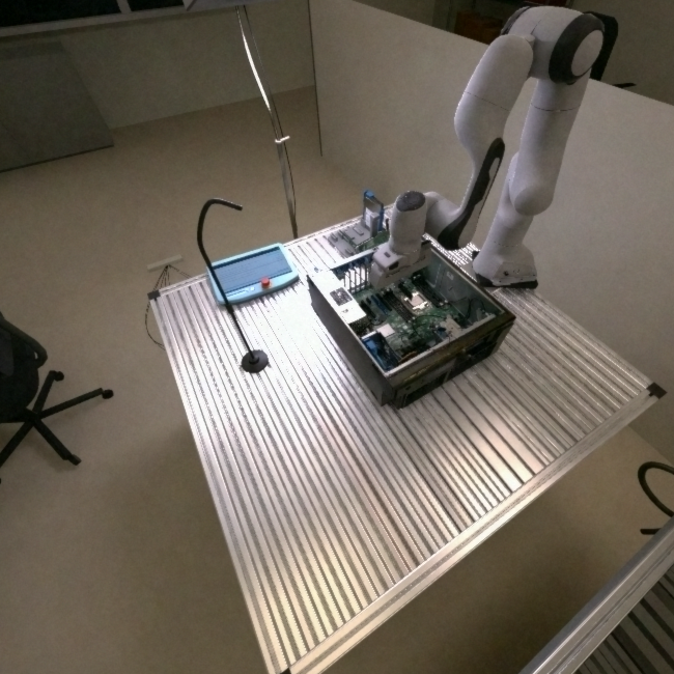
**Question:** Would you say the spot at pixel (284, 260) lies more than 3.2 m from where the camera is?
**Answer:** No

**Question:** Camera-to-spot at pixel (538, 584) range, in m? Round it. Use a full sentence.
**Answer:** The spot at pixel (538, 584) is at a depth of 1.3 m.

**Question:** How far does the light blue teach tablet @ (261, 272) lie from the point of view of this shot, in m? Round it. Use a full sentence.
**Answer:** The light blue teach tablet @ (261, 272) appears at a camera distance of 1.2 m.

